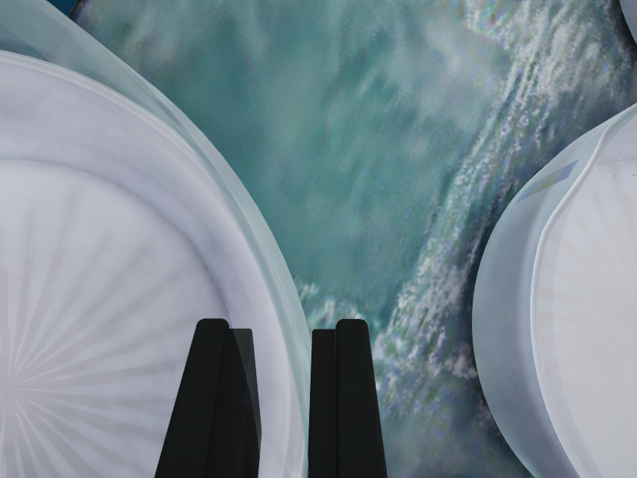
How far is it from point x=110, y=212 over to point x=511, y=439? In inches, please.
Looks like 6.2 inches.
Which lies at the greater depth: point x=207, y=397 or point x=511, y=439?
The farther one is point x=511, y=439.
So how far is point x=2, y=341 from point x=72, y=242? In inches, please.
That's roughly 1.4 inches.
What's the spatial distance between point x=66, y=281 and point x=207, y=397? In inches, please.
Best guess: 6.6 inches.
For this image, determine the depth of point x=66, y=281. In inches, please.
Roughly 10.1 inches from the viewpoint.
Can you tell how far point x=88, y=131 is from the camera? In inches, please.
About 9.2 inches from the camera.
i need the depth for point x=110, y=212
In inches, please.
10.2 inches or so.
Please tell me the depth of point x=72, y=242 as seen from the camera. In inches, please.
Somewhere near 10.1 inches.
